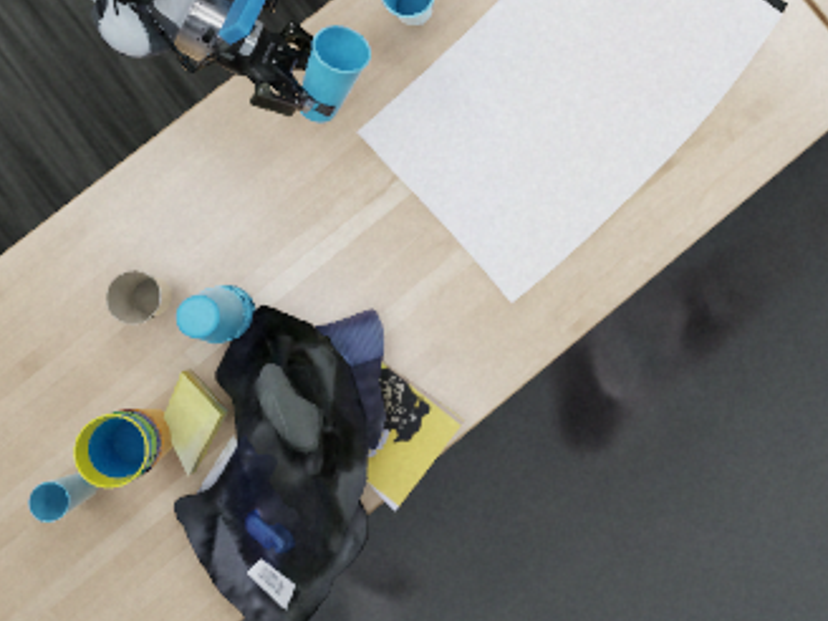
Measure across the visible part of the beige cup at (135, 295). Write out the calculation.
Actual span ≈ 7.8 cm
Opposite edges: (108, 309), (163, 282)
Span in pixels = sqrt((163 - 108)^2 + (309 - 282)^2) = 61 px
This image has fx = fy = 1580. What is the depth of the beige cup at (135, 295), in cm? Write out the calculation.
Distance from the camera = focal length * actual span / span in pixels = 1580 * 7.8 / 61 = 202.0 cm
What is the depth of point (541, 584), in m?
3.186
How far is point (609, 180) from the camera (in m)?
2.276
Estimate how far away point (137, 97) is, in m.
3.240
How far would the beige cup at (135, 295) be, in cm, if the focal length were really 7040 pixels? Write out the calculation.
Distance from the camera = focal length * actual span / span in pixels = 7040 * 7.8 / 61 = 900.2 cm
